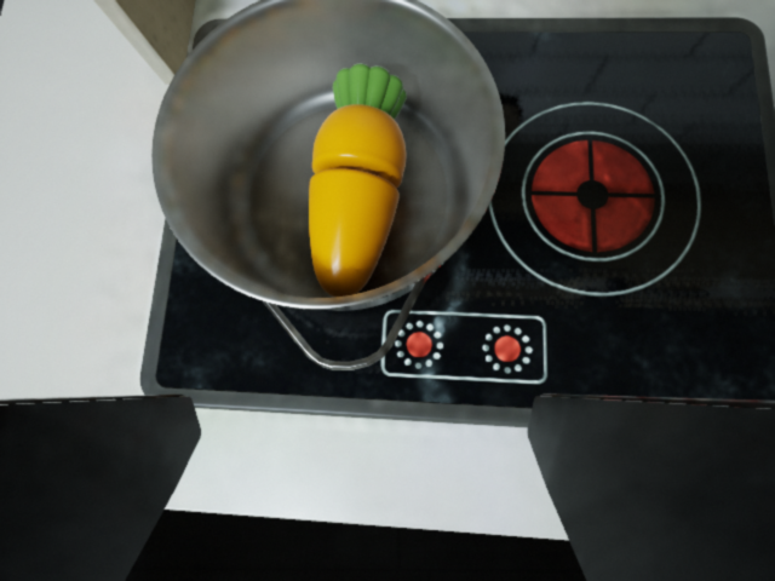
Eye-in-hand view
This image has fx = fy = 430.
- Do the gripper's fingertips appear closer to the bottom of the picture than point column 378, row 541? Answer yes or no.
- No.
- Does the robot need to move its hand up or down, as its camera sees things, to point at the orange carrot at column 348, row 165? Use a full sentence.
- Seen from the hand camera, aiming at the orange carrot at column 348, row 165 calls for a shift up.
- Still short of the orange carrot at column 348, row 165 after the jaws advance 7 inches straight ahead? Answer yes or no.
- no
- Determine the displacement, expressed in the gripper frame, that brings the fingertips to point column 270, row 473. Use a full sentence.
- The displacement from the fingertips to point column 270, row 473 in the end-effector frame is 1.7 inches left, 3.3 inches down and 1.9 inches forward.
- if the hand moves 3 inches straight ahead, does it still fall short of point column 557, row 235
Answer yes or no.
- yes
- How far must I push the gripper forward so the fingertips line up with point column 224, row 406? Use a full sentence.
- Measured along the approach axis, the fingertips are short of point column 224, row 406 by 2.6 inches.
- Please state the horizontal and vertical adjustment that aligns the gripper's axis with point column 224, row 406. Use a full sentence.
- The sideways and vertical offset from the gripper's axis to point column 224, row 406 is 2.5 inches left and 2.4 inches down.
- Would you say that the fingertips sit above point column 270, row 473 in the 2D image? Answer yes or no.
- Yes.
